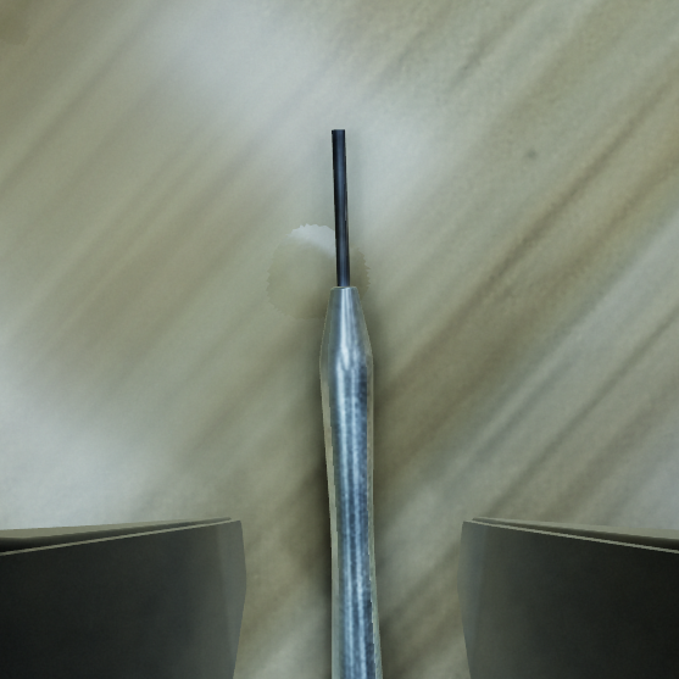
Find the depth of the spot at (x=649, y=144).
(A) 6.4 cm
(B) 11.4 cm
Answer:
(B)
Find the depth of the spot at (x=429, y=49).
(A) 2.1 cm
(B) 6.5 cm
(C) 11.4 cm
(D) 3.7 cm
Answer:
(C)
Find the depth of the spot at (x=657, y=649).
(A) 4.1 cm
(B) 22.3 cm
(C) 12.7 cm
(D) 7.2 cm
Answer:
(A)
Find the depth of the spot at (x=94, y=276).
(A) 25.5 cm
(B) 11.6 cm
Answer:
(B)
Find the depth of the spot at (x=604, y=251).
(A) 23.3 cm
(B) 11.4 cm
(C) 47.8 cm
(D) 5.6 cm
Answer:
(B)
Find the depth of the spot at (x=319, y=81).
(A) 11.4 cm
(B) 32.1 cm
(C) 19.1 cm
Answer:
(A)
